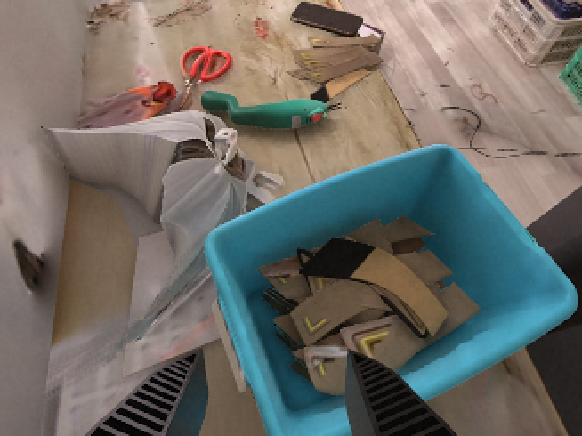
Q1. Of the white plastic bag at (184, 182) and the strap at (371, 333), which has the smaller depth?
A1. the strap

Q2. From this vantage point, how far off is the point at (554, 381)? Report lengths in millimetres.
A2. 670 mm

Q3. If I drew a straight line from the strap at (371, 333) to the white plastic bag at (184, 182), how long would it be? Report lengths in millimetres.
A3. 284 mm

Q4. Looking at this photo, is the point at (323, 346) or the point at (330, 155) farther from where the picture was taken?
A4. the point at (330, 155)

Q5. Looking at this photo, would you say the point at (488, 225) is nearer to the camera than the point at (508, 93)?
A5. yes

Q6. Which of the point at (342, 379) or the point at (178, 145) is the shorter distance from the camera?
A6. the point at (342, 379)

Q7. Please estimate how far the point at (554, 381) lies from the point at (330, 155). Report lengths in millimetres.
A7. 653 mm

Q8. What is the true 3D distance from the point at (178, 145) to the point at (342, 379)? Report lengths in millimetres.
A8. 350 mm

